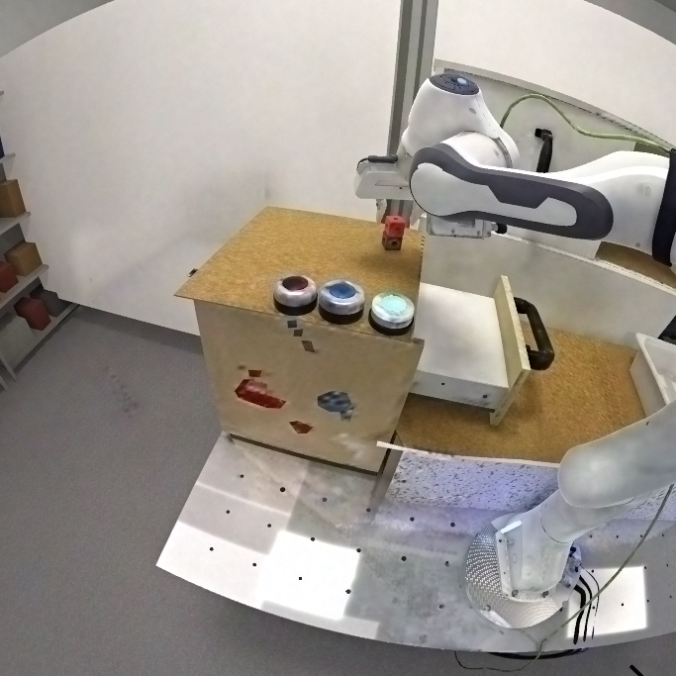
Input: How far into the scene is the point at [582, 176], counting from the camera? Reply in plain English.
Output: Seen from the camera, the point at [582, 176] lies at a depth of 278 millimeters.
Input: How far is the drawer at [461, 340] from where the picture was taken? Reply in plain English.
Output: The drawer at [461, 340] lies at roughly 707 millimeters from the camera.
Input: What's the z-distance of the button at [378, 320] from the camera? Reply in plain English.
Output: The button at [378, 320] lies at roughly 537 millimeters from the camera.
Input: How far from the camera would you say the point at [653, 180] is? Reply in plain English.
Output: From the lens, the point at [653, 180] is about 235 millimeters away.
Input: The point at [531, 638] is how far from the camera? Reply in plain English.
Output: Looking through the camera, the point at [531, 638] is about 503 millimeters away.
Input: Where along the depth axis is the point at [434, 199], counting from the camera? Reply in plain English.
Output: The distance between the camera and the point at [434, 199] comes out to 403 millimeters.
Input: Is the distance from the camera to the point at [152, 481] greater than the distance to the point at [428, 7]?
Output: yes
